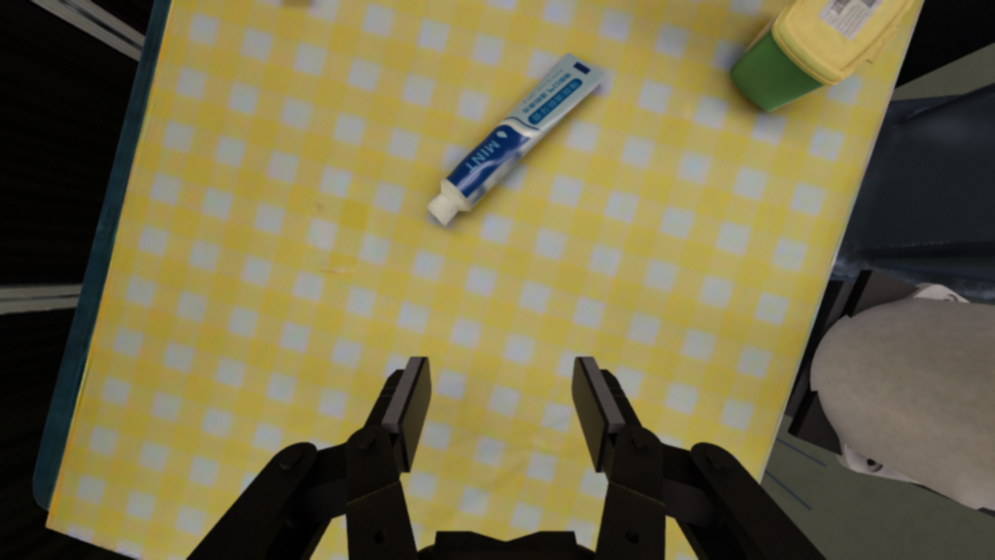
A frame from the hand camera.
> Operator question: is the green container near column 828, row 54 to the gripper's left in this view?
No.
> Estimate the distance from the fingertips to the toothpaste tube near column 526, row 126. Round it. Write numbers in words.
Twenty-three centimetres.
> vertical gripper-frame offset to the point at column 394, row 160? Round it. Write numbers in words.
Up eight centimetres.
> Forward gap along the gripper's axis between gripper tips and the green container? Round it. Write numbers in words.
Seventeen centimetres.
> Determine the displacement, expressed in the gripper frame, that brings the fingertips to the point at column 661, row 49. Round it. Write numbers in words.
Right fifteen centimetres; up eighteen centimetres; forward twenty-five centimetres.
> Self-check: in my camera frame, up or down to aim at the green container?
Up.
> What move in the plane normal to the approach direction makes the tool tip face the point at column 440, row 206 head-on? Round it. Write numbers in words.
Left five centimetres; up four centimetres.
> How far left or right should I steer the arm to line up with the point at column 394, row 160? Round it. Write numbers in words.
Left ten centimetres.
